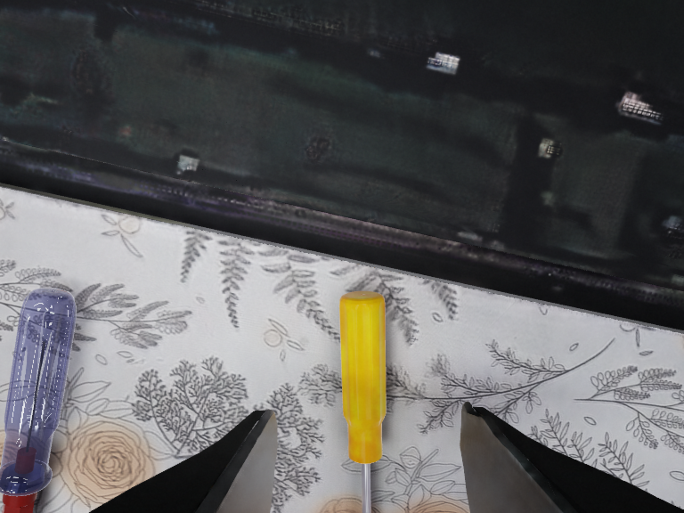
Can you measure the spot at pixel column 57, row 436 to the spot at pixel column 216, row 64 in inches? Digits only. 6.7
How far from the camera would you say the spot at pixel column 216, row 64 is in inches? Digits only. 8.1
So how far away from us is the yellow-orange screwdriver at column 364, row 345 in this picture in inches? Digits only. 8.0
